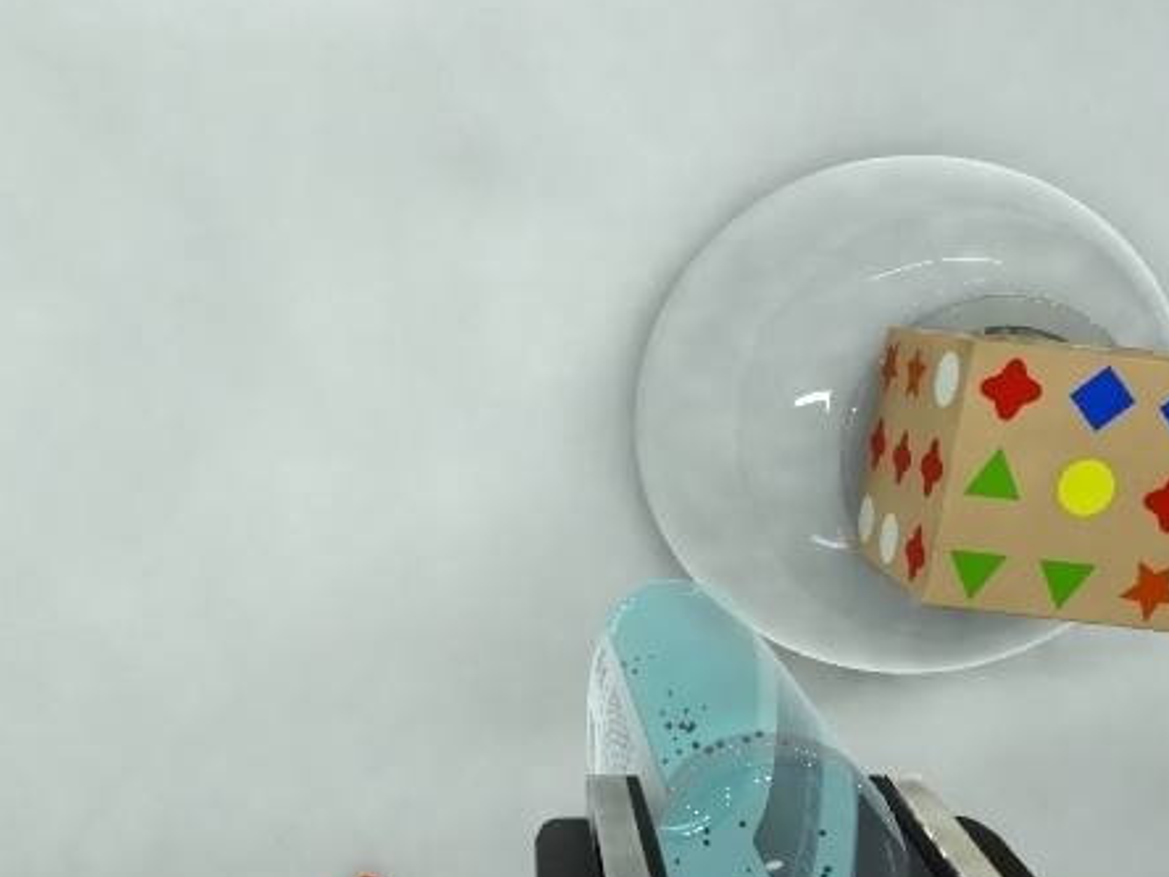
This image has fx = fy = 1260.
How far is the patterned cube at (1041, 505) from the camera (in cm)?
24.7
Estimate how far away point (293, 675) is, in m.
0.394
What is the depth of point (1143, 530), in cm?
24.8
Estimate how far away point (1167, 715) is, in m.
0.403
